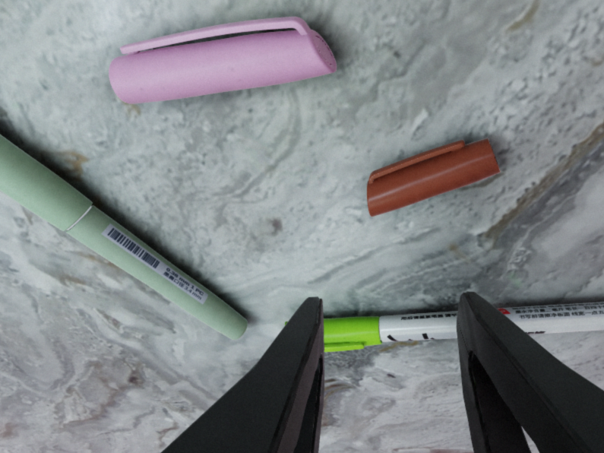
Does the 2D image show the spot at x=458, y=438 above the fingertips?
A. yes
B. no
B
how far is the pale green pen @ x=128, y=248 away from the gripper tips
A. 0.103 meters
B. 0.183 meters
A
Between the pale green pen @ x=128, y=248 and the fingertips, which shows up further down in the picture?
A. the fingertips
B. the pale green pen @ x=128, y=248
A
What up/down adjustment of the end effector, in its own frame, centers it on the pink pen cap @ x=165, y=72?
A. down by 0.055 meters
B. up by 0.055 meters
B
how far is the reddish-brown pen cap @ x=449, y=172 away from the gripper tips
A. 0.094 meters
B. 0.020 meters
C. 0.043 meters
C
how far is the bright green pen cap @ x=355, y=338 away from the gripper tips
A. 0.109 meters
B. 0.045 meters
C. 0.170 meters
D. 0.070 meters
D
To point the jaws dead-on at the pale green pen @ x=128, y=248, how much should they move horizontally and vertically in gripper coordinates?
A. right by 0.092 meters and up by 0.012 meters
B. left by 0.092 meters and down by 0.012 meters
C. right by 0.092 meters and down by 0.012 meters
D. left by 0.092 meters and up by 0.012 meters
B
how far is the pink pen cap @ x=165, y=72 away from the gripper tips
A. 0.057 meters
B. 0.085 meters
B
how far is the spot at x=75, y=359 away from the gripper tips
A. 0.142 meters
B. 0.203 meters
B
